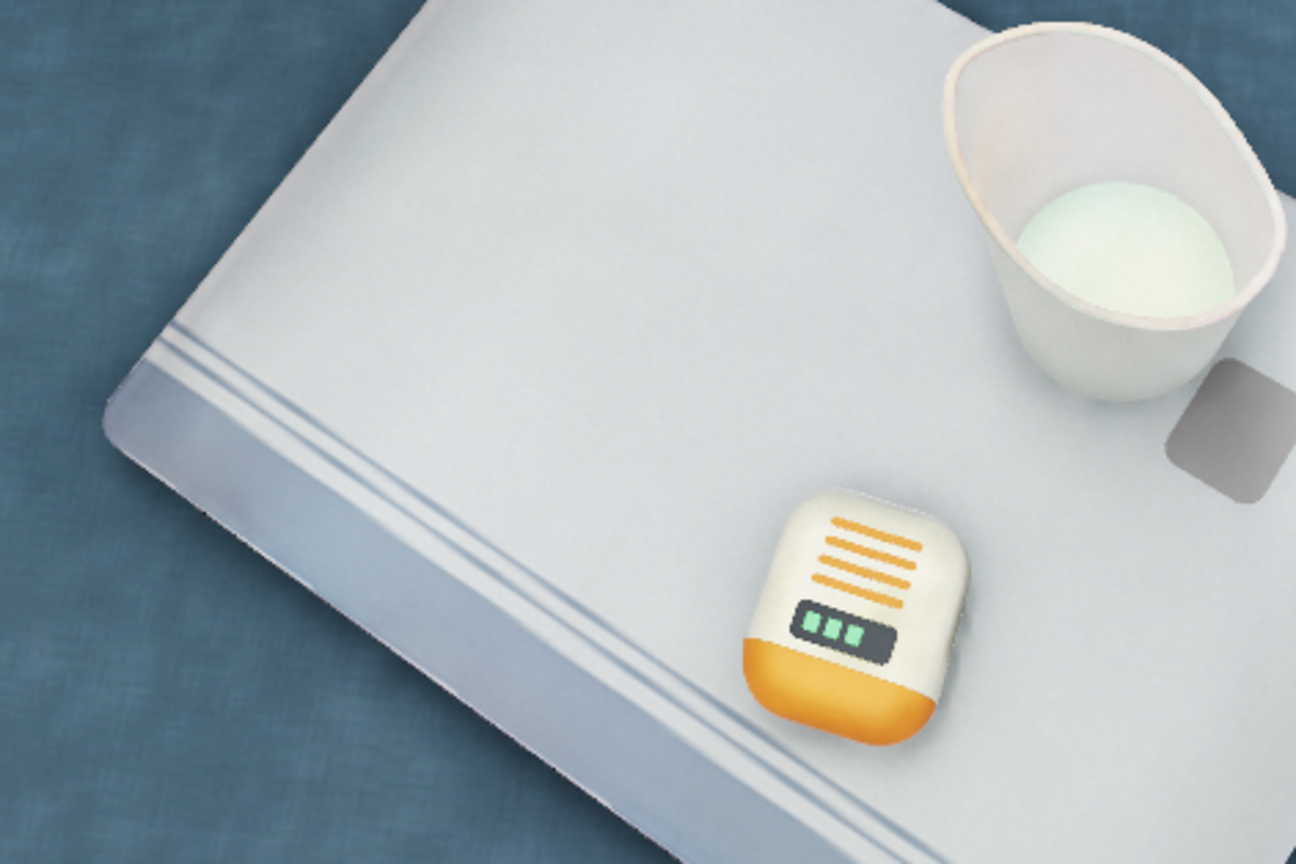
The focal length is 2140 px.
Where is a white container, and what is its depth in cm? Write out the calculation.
Location: (1170, 204)
Edges: (1053, 22), (1191, 376)
Span in the image = sqrt((1191 - 1053)^2 + (376 - 22)^2) = 380 px
Real span: about 8.6 cm
Distance = focal length * real span / span in the image = 2140 * 8.6 / 380 = 48.4 cm
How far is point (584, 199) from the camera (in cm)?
54.5
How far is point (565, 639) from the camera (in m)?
0.503
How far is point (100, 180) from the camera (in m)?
0.581
